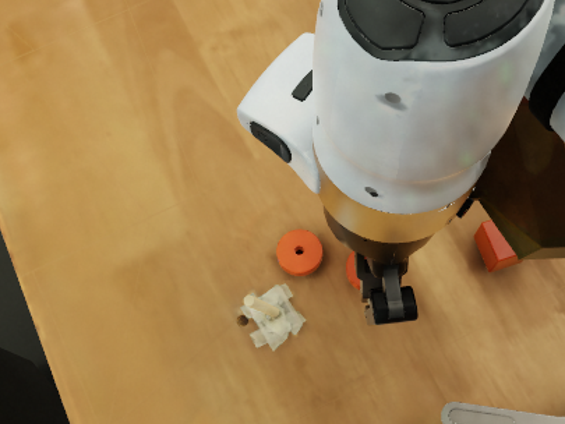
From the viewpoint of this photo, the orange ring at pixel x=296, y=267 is 59 centimeters away.
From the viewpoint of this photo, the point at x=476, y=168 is 35 centimeters away.
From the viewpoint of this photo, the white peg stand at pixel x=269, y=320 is 58 centimeters away.
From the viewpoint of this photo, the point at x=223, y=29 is 68 centimeters away.
